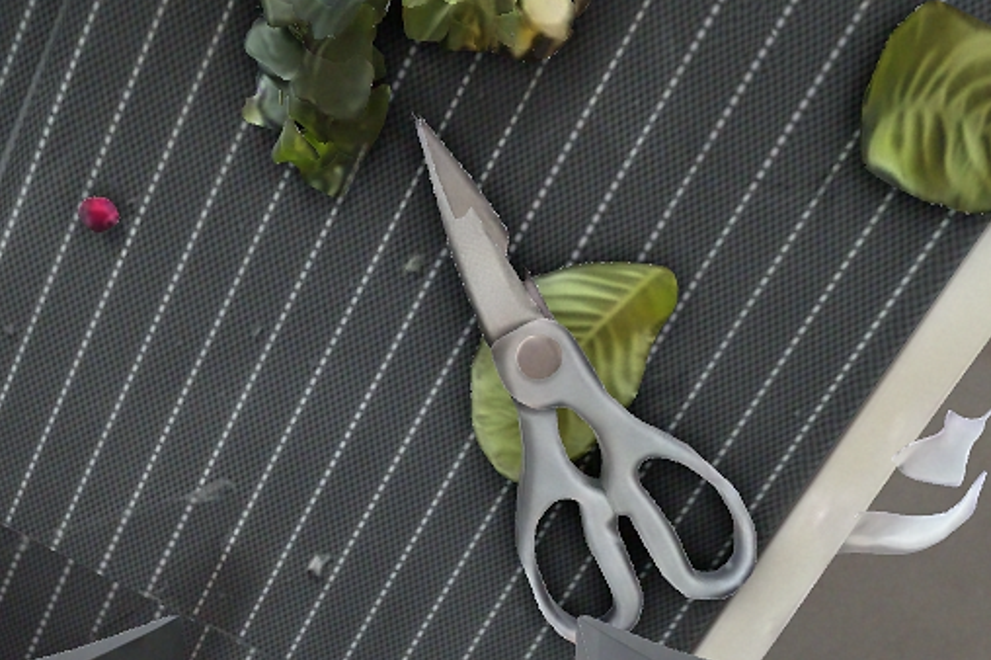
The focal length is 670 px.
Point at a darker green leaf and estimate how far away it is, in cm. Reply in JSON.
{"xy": [958, 61], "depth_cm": 21.0}
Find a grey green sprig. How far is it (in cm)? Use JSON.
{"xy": [307, 65], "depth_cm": 20.8}
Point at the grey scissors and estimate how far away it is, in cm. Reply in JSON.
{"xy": [558, 373], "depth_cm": 22.0}
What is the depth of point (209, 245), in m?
0.237
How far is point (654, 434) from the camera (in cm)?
22.4
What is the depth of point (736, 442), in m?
0.238
